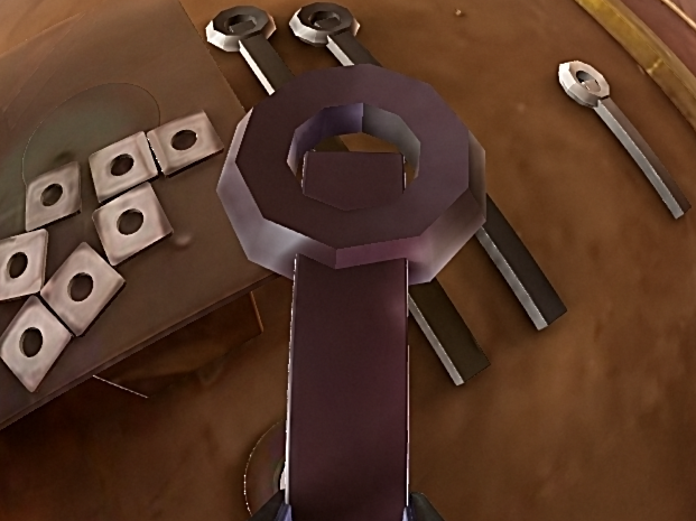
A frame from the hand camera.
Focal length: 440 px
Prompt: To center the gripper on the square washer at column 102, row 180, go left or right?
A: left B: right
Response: A

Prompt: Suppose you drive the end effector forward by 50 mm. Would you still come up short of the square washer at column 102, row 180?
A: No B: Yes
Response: B

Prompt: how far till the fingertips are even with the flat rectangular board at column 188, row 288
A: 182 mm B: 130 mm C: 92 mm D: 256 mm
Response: C

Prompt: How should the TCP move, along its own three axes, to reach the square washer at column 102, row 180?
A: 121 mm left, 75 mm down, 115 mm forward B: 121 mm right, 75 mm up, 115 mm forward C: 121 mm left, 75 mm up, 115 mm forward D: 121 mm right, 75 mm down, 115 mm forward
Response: C

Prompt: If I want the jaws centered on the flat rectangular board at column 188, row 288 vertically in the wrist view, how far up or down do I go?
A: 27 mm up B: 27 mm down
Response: A

